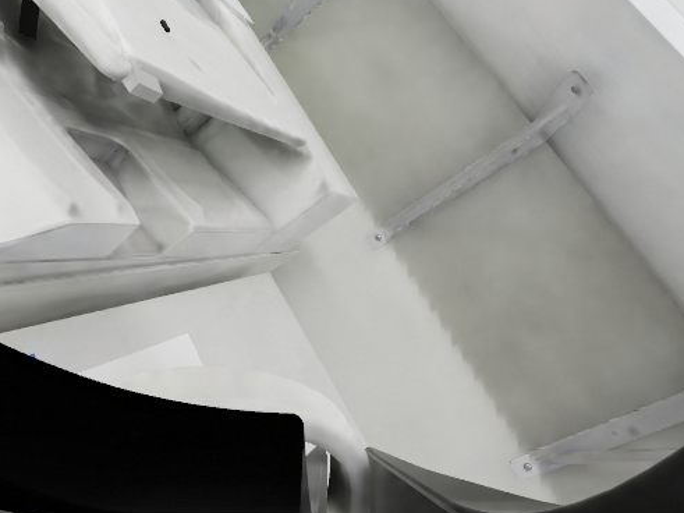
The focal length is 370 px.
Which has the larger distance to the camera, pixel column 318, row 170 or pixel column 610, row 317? pixel column 610, row 317
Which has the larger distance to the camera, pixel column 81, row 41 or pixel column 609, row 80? pixel column 609, row 80
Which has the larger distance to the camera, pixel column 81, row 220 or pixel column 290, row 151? pixel column 290, row 151
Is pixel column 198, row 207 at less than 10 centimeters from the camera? no
